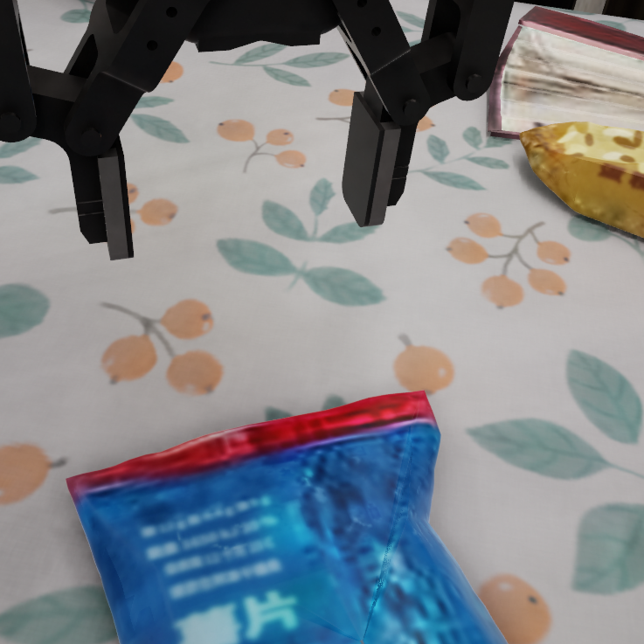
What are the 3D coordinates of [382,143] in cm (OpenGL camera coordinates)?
(1.7, 5.1, -22.8)

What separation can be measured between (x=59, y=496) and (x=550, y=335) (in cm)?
20.5

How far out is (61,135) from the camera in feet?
0.658

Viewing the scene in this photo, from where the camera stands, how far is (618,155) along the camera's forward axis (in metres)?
0.409

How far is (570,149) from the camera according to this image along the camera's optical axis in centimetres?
41.8

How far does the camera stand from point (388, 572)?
0.227m

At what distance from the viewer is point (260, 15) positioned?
0.622ft

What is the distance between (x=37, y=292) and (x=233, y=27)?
18.6 centimetres

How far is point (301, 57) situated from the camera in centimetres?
51.3

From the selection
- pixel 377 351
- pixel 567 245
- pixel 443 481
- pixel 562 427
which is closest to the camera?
pixel 443 481

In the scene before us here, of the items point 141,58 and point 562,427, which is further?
point 562,427

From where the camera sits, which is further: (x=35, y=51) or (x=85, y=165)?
(x=35, y=51)

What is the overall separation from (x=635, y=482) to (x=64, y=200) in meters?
0.278

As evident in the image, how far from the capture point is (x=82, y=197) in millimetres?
215

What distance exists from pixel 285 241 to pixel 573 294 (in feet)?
0.439

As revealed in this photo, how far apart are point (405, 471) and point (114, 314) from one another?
0.464 feet

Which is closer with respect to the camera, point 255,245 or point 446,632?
point 446,632

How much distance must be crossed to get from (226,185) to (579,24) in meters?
0.293

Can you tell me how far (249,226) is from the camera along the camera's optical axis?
381 mm

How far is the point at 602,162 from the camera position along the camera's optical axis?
0.399 meters

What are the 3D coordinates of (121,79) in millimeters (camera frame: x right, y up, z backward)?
(-47, 57, -187)

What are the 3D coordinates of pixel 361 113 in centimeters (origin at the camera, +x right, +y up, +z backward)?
(1.2, 6.2, -23.6)

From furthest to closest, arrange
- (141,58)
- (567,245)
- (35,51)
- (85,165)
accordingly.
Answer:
1. (35,51)
2. (567,245)
3. (85,165)
4. (141,58)
